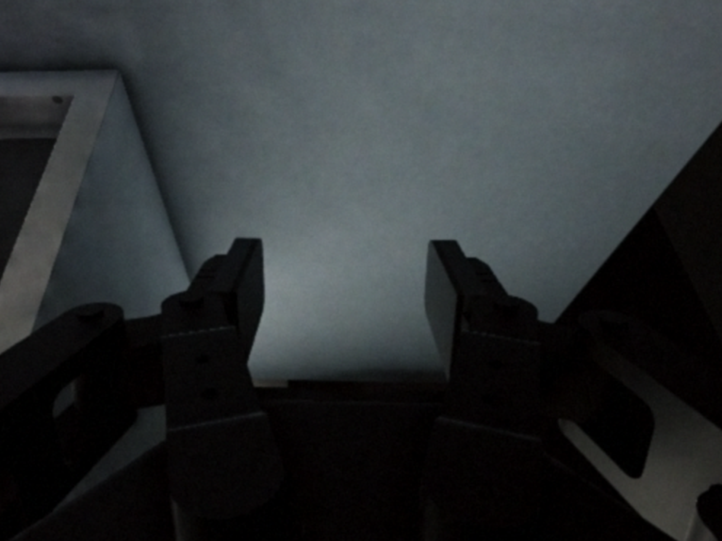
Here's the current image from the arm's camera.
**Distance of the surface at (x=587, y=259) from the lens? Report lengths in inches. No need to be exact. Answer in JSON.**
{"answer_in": 19}

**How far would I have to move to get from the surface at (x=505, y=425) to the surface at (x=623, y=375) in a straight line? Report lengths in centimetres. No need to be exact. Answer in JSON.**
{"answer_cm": 4}

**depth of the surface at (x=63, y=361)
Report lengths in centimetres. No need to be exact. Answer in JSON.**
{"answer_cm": 9}

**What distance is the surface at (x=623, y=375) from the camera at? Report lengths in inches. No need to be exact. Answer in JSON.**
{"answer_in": 4}

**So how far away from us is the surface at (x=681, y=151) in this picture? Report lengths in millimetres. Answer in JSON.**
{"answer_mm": 386}

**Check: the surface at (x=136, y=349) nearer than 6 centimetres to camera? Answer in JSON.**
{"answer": false}

